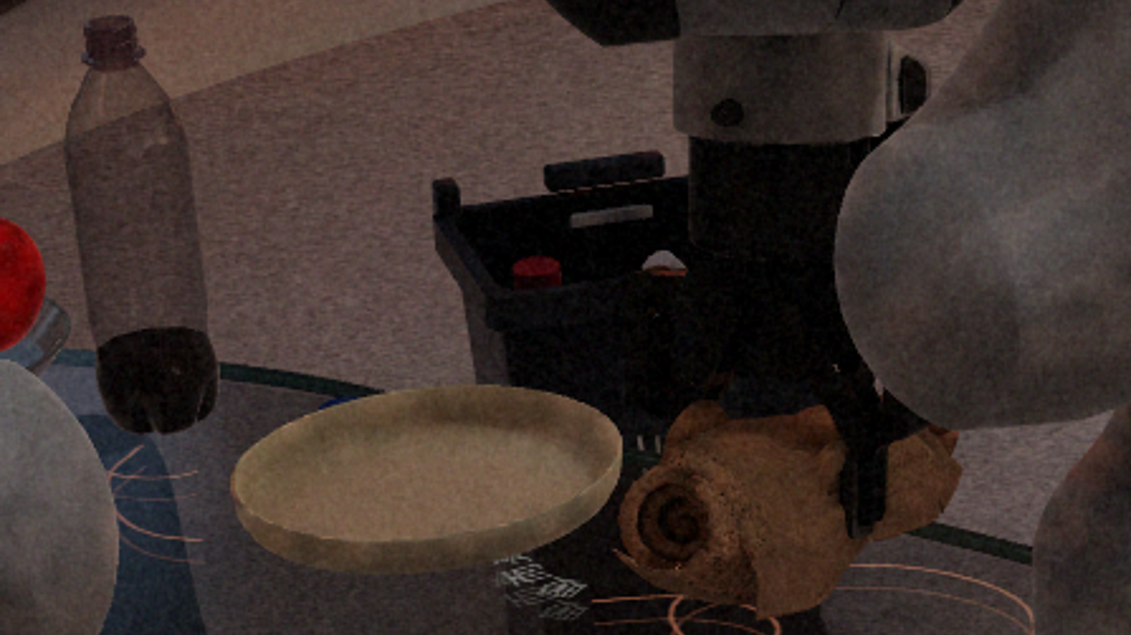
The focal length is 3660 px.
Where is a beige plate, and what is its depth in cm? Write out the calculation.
Location: (406, 492)
Edge pixels: (235, 501), (622, 458)
Apparent size = √((622 - 235)² + (501 - 458)²) = 389 px
Actual size ≈ 19.5 cm
Distance from the camera = focal length · actual size / apparent size = 3660 · 19.5 / 389 = 183.5 cm
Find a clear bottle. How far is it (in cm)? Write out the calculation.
Location: (142, 137)
Edge pixels: (107, 15), (166, 434)
Apparent size = √((166 - 107)² + (434 - 15)²) = 423 px
Actual size ≈ 22.4 cm
Distance from the camera = focal length · actual size / apparent size = 3660 · 22.4 / 423 = 193.8 cm
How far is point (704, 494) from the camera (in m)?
1.46
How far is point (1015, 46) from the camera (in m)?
1.13
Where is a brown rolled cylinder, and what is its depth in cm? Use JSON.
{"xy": [757, 547], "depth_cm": 146.5}
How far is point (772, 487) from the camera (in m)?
1.50
